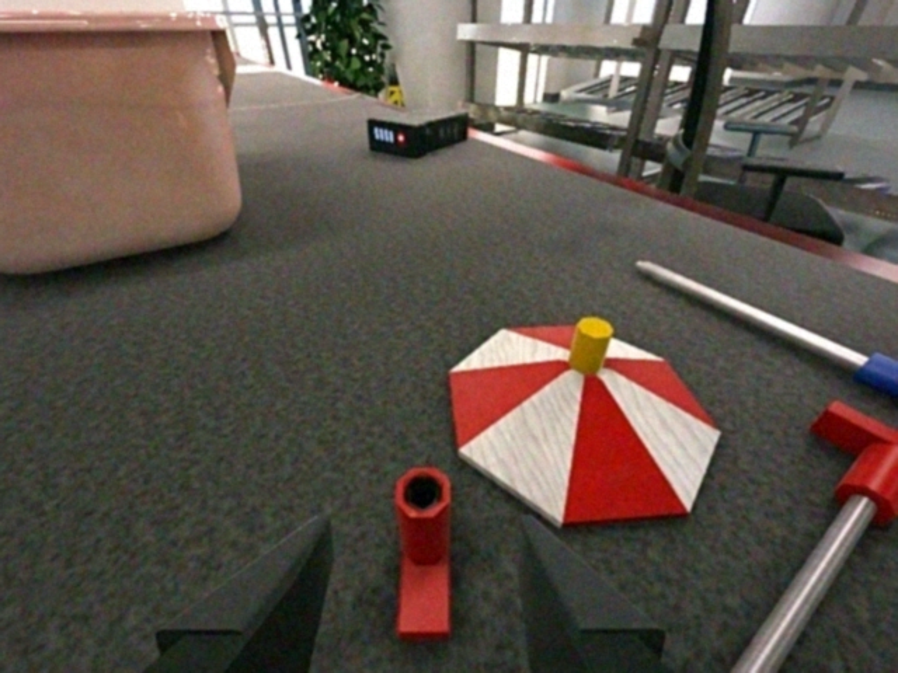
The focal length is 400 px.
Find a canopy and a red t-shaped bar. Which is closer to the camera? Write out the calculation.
Canopy: pixel (590, 394), depth ≈ 16.1 cm
Red t-shaped bar: pixel (421, 616), depth ≈ 11.4 cm
Depths: 11.4 < 16.1
Answer: red t-shaped bar
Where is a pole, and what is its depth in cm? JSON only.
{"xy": [880, 366], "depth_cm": 19.0}
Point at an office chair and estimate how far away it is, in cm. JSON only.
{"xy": [689, 163], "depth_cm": 128.9}
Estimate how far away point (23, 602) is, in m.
0.124
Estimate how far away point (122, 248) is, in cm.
28.9
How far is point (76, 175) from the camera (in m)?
0.248
